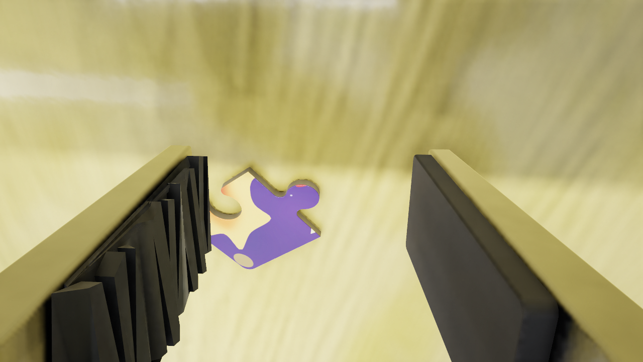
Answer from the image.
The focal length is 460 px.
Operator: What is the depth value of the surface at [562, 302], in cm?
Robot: 3.9 cm.
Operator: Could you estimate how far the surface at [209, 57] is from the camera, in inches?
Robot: 4.0 in.
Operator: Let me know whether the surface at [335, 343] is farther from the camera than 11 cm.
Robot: Yes.
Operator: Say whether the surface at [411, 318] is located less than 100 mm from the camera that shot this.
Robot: No.
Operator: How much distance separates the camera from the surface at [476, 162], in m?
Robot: 0.115 m.
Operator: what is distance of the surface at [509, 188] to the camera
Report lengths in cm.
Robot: 12.0 cm.
